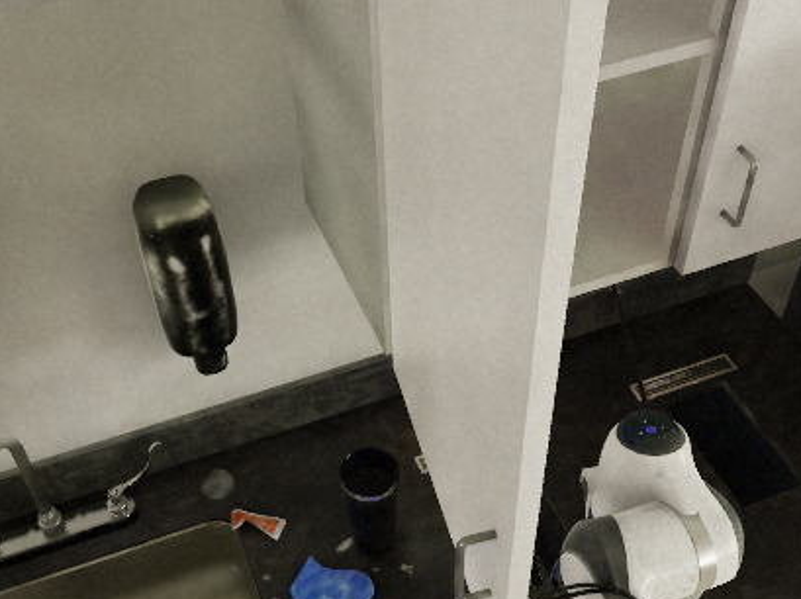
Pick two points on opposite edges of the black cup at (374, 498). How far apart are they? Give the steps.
Physical size ~ 7.5 cm
Opposite edges: (345, 498), (397, 498)
Size in pixels = 397 - 345 = 52 px
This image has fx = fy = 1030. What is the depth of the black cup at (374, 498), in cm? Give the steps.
Distance = focal length * physical size / size in pixels = 1030 * 7.5 / 52 = 148.6 cm
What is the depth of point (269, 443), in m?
1.726
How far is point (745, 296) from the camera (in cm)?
191.5
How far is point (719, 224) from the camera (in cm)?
126.2
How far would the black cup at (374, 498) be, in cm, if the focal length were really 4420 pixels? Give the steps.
Distance = focal length * physical size / size in pixels = 4420 * 7.5 / 52 = 637.5 cm
